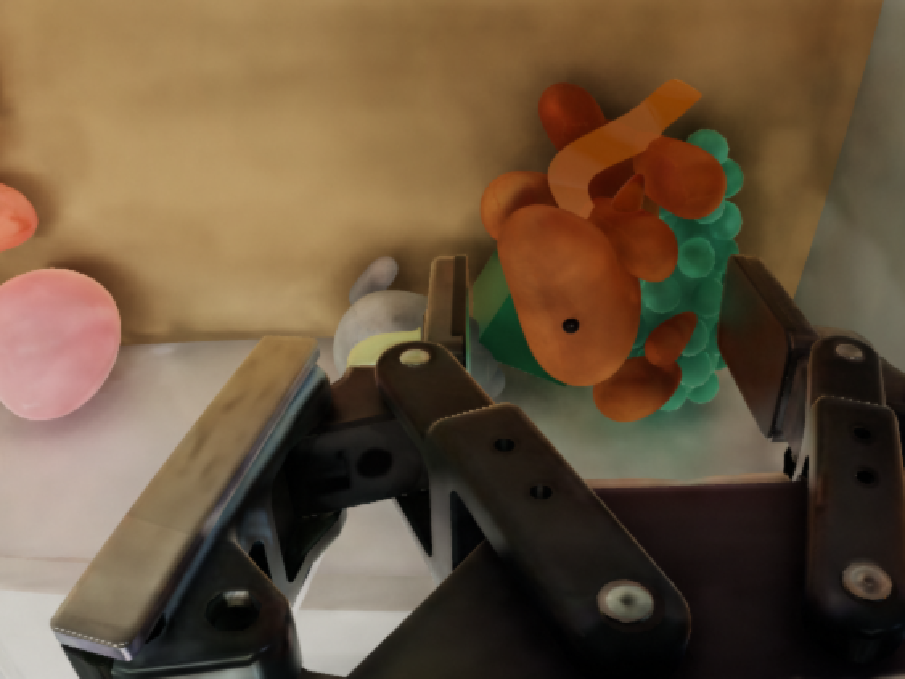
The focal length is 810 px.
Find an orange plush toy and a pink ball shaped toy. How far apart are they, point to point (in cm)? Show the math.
Orange plush toy: pixel (576, 253), depth ≈ 15.5 cm
Pink ball shaped toy: pixel (61, 340), depth ≈ 19.1 cm
Gap across the image ≈ 12.5 cm
Depth gap = 19.1 - 15.5 = 3.6 cm
Distance = sqrt(gap across the image^2 + depth gap^2) = sqrt(12.5^2 + 3.6^2) = 13.0 cm
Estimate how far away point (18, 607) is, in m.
0.167
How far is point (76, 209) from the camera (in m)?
0.210
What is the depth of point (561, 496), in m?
0.086
